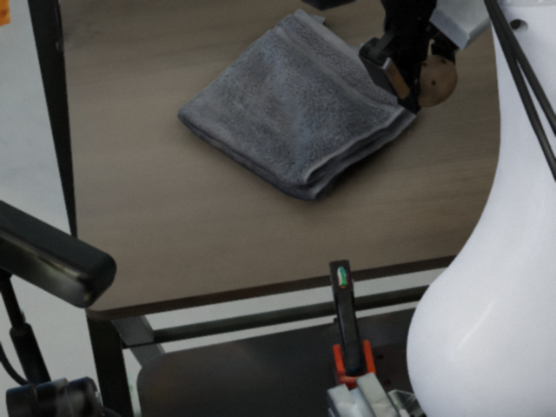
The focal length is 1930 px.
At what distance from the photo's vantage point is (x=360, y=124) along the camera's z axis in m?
1.750

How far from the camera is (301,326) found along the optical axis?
8.322 feet

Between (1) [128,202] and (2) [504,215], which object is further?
(1) [128,202]

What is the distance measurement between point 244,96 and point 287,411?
0.400 m

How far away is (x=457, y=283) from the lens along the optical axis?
1.022 metres

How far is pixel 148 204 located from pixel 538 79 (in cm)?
84.5

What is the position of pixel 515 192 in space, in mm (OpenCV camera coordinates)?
(124, -8, 1006)

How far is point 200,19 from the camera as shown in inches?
75.12

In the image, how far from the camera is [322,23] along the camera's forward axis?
1.861 metres

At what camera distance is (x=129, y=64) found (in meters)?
1.876

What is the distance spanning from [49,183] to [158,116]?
943mm

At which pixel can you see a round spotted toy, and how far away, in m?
[442, 87], 1.685 m

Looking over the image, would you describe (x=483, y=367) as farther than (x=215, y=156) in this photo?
No

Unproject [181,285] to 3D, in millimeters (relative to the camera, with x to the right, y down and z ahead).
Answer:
(-85, 67, 1690)

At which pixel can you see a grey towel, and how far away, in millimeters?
(290,108), 1787 millimeters

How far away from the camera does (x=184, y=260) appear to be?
1.709m

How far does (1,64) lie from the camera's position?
291.3cm

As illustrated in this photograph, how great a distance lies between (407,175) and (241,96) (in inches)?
7.09

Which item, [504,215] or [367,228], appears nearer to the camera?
[504,215]
